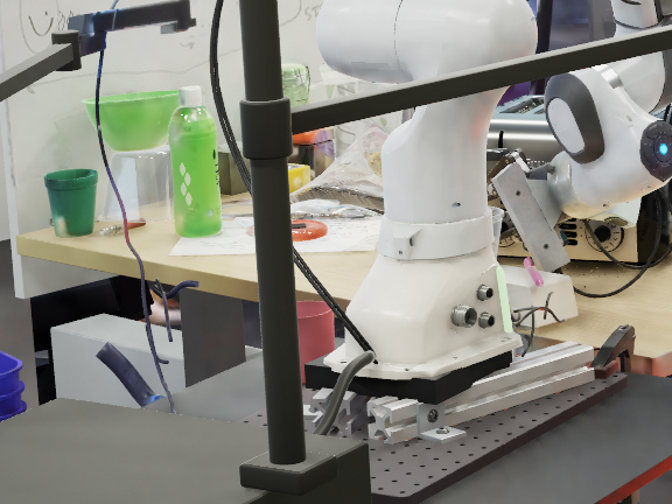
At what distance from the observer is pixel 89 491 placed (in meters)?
2.346

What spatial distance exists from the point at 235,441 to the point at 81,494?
18.7 centimetres

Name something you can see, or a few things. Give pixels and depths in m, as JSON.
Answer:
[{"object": "green bottle", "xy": [187, 170], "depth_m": 3.660}, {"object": "dark green cup", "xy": [69, 209], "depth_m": 3.720}]

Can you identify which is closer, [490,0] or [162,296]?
[490,0]

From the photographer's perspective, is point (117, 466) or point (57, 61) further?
point (57, 61)

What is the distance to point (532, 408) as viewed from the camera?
109.31 inches

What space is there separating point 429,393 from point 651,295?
0.622m

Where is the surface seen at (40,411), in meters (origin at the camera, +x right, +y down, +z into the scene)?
(-0.293, 0.158, 2.603)

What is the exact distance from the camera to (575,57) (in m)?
2.513

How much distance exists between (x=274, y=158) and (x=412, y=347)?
0.514 metres

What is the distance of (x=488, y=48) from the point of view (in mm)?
2661

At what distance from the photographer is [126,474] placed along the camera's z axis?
2.389m

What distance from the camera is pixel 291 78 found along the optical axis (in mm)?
4036

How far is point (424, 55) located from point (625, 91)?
50.6 cm

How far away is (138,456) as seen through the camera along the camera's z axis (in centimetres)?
243.9

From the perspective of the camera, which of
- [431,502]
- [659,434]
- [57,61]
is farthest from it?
[57,61]

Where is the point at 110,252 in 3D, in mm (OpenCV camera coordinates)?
(-312, 1, 3630)

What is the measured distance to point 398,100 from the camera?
2.352 meters
